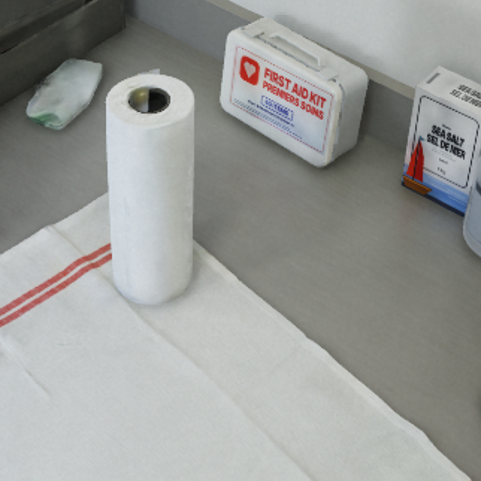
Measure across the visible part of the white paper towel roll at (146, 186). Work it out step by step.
Actual size ≈ 9.1 cm
Edges: (109, 186), (192, 186)
Size in pixels = 192 − 109 = 83 px
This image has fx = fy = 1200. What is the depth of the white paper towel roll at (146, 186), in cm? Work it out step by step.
Distance = focal length × actual size ÷ size in pixels = 1200 × 9.1 ÷ 83 = 131.6 cm
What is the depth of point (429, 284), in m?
1.430
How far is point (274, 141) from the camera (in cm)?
162.9
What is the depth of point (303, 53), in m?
1.572
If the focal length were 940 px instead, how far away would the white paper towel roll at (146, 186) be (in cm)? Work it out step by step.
Distance = focal length × actual size ÷ size in pixels = 940 × 9.1 ÷ 83 = 103.1 cm
